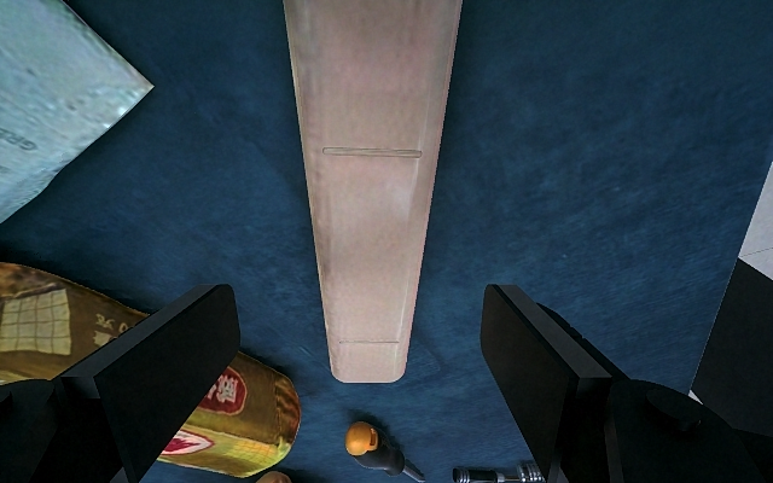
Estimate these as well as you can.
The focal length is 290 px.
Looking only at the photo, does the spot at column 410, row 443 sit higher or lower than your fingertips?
The spot at column 410, row 443 is lower in the photo.

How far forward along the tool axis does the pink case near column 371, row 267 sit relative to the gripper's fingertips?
About 3.4 centimetres along the axis.

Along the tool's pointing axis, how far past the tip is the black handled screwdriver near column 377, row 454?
Close to 10.8 centimetres.

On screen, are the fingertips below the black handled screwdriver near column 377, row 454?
No.

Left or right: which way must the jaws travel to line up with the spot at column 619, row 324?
Right, judging by the image.

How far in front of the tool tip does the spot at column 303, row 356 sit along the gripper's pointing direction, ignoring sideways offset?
About 9.2 centimetres.

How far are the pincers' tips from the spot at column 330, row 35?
Around 7.2 centimetres to the spot at column 330, row 35.

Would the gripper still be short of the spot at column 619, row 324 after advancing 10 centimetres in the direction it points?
No.

